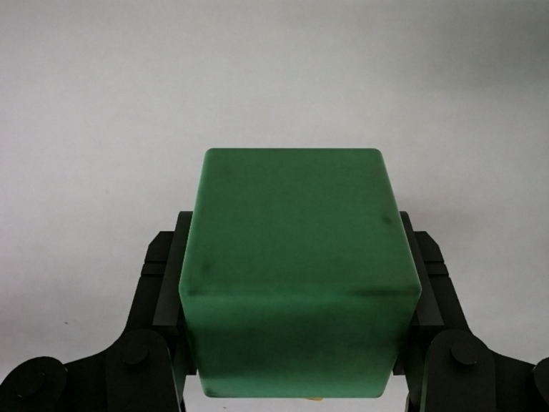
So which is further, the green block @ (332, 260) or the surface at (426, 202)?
The surface at (426, 202).
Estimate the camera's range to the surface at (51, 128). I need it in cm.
I'd estimate 23.1 cm.
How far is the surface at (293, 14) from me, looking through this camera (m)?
Roughly 0.193 m from the viewpoint.
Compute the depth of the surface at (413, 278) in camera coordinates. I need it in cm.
8.6 cm from the camera.
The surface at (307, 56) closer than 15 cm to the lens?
No.
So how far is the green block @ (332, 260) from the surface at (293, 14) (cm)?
Looks like 14.0 cm.
